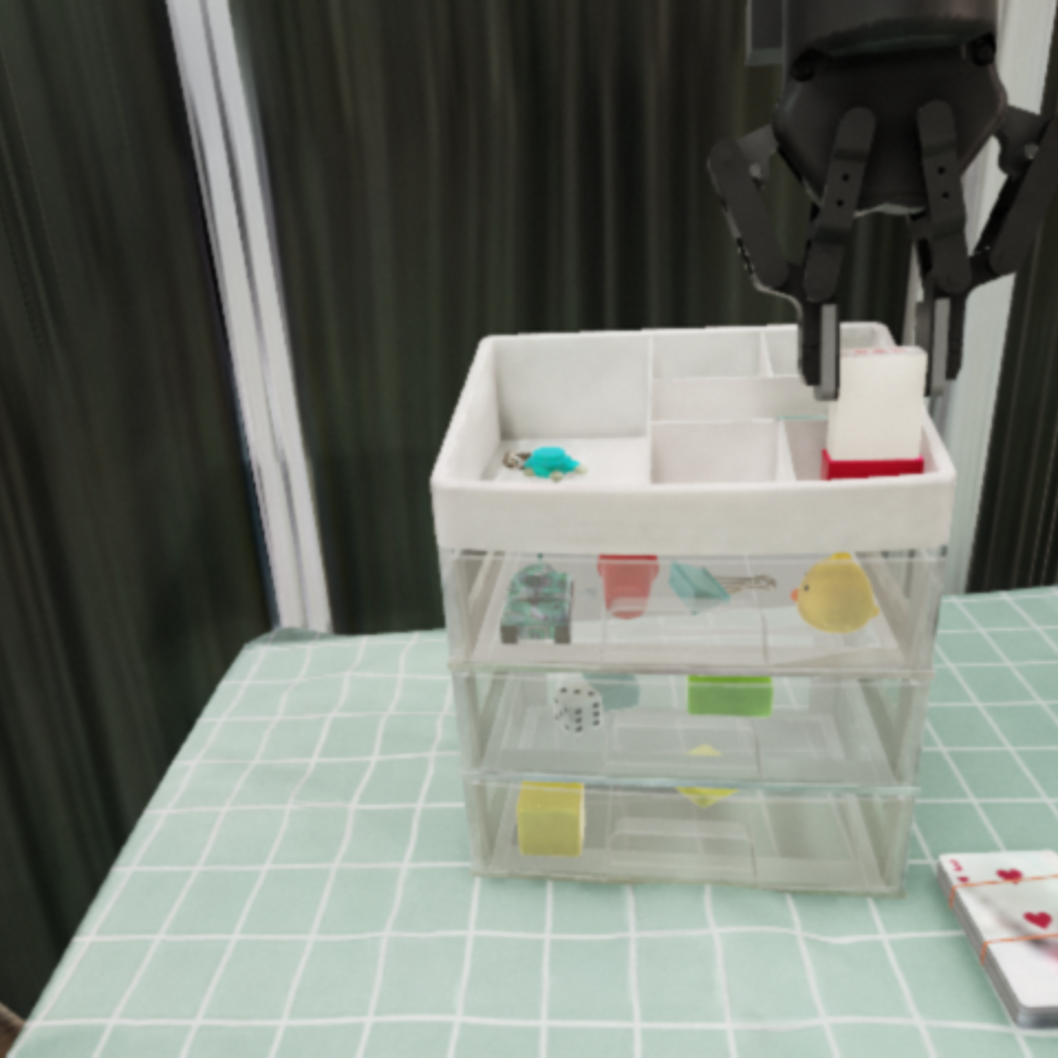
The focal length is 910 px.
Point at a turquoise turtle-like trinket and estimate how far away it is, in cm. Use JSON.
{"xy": [554, 466], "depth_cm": 45.1}
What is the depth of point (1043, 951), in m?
0.383
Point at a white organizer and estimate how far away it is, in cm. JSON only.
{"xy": [686, 426], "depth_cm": 41.2}
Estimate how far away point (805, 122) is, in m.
0.343
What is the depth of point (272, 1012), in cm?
39.3
